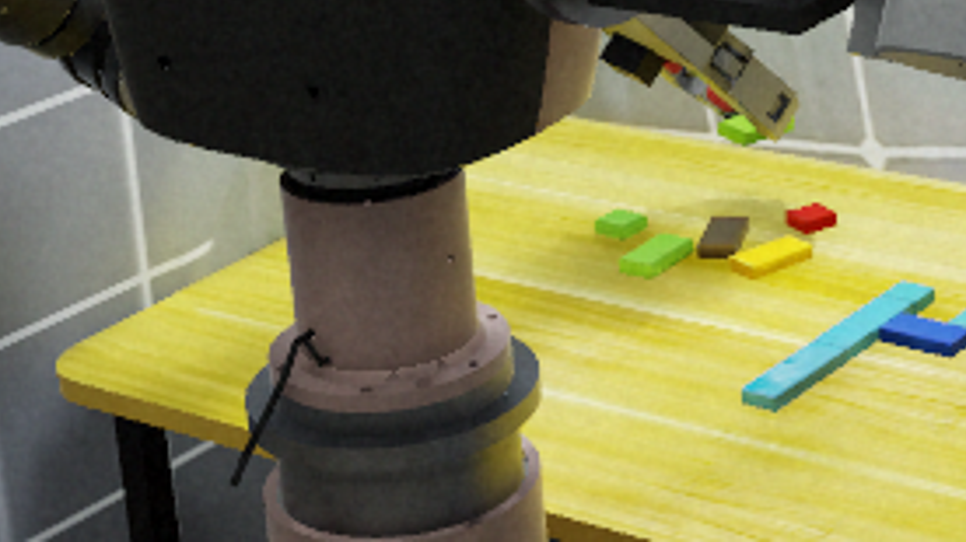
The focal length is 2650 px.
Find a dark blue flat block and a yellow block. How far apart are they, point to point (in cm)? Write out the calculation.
Dark blue flat block: at (950, 337), depth ≈ 183.2 cm
Yellow block: at (771, 264), depth ≈ 197.9 cm
Offset in the image plane ≈ 12.7 cm
Depth offset = 197.9 − 183.2 = 14.7 cm
Straight-line distance = √(offset in the image plane² + depth offset²) = √(12.7² + 14.7²) = 19.4 cm
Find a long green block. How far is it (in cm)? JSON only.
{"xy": [673, 246], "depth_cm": 201.3}
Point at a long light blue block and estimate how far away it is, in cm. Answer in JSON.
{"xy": [799, 365], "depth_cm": 180.2}
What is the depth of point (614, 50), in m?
1.950
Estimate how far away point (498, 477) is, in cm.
146.4
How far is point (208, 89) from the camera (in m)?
1.364
